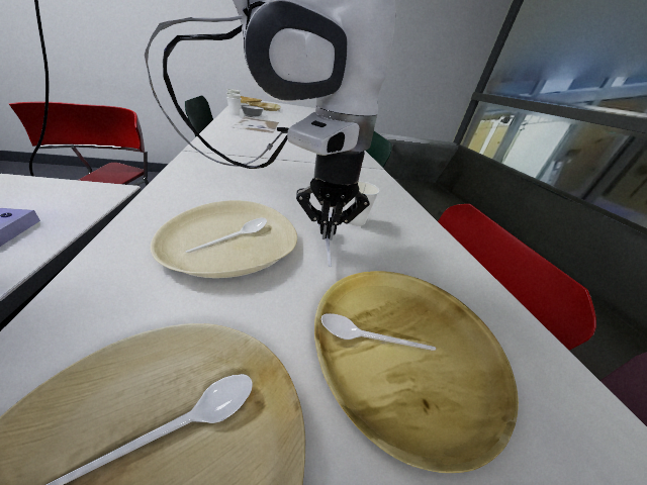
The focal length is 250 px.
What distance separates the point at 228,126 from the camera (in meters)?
1.210

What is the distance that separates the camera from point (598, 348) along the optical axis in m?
0.912

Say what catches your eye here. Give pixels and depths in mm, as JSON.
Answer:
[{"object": "brown plate", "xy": [454, 403], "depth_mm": 285}, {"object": "white spoon", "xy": [219, 394], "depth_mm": 256}, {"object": "red chair", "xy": [86, 119], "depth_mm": 1181}, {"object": "beige plate", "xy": [163, 248], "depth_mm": 422}]

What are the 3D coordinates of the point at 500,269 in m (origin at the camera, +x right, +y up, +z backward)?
(0.447, -0.067, -0.622)

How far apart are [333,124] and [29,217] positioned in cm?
52.6

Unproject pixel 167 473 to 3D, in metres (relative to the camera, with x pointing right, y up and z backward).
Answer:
(-0.130, -0.192, -0.206)

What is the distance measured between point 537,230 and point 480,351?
4.921 feet

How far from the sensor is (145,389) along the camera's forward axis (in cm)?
25.3

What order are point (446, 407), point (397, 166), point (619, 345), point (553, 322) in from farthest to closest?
point (397, 166), point (619, 345), point (553, 322), point (446, 407)

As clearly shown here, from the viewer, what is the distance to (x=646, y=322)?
99.6cm

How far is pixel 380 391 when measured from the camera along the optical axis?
0.284m

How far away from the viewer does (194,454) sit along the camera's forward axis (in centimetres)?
21.8

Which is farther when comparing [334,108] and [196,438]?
[334,108]

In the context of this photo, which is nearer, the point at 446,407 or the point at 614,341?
the point at 446,407

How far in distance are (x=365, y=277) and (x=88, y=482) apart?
1.202ft

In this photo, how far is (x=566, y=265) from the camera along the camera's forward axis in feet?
4.162

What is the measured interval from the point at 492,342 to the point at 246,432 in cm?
32.8

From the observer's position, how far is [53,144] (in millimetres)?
1168
